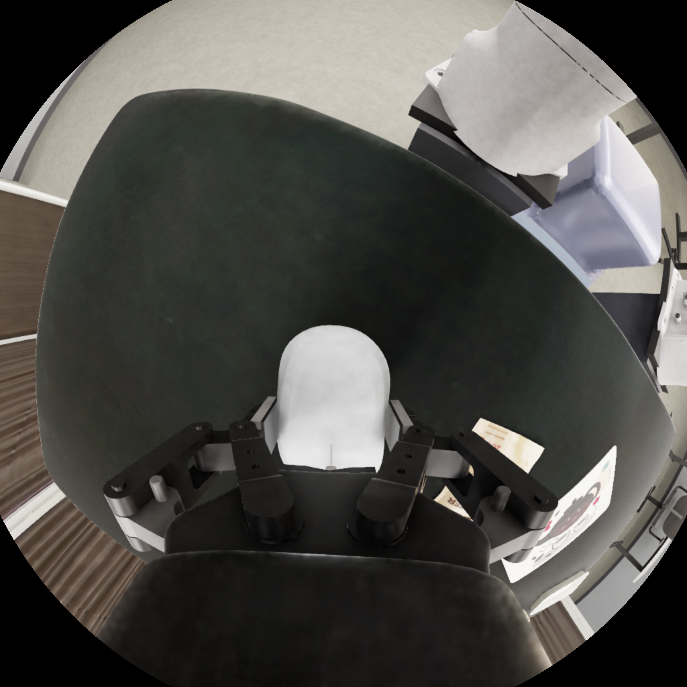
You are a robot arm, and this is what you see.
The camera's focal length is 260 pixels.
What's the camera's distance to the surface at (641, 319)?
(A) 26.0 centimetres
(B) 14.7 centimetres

A

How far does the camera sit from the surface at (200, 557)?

2.1 centimetres

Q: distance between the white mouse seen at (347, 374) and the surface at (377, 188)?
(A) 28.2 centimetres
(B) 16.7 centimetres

B

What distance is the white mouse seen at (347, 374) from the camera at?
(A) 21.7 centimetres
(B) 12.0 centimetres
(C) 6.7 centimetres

B

